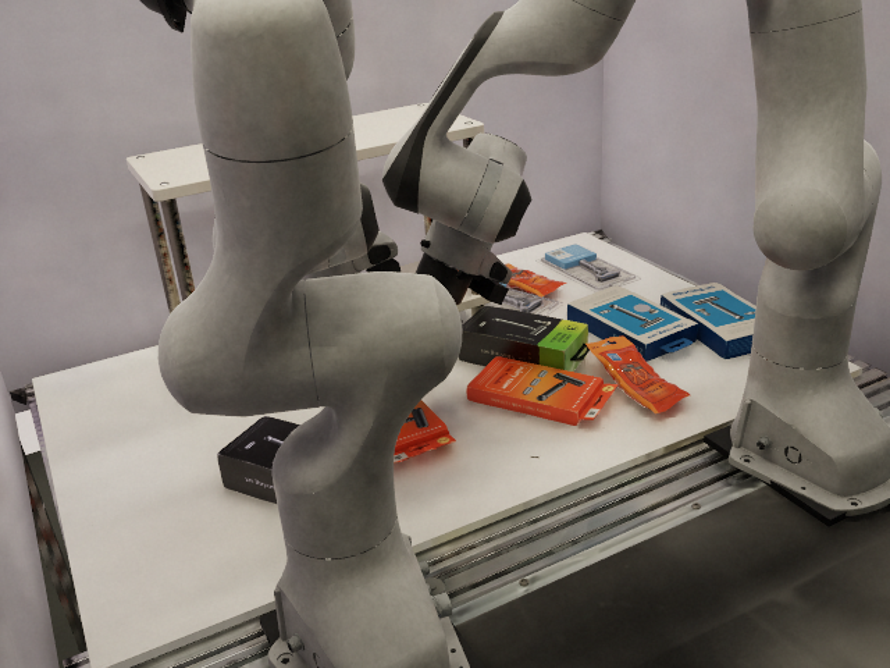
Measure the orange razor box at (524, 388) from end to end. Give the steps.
True span ≈ 19.7 cm
Opposite edges: (474, 377), (603, 405)
Span in the image = √((603 − 474)² + (405 − 377)²) = 132 px
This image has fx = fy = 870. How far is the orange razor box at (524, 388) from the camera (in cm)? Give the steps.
Depth = focal length × true span ÷ span in the image = 870 × 19.7 ÷ 132 = 129.8 cm
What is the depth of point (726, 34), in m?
1.451
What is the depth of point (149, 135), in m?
1.396
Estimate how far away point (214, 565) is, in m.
1.013
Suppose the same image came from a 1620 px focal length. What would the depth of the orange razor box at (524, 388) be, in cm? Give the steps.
Depth = focal length × true span ÷ span in the image = 1620 × 19.7 ÷ 132 = 241.8 cm
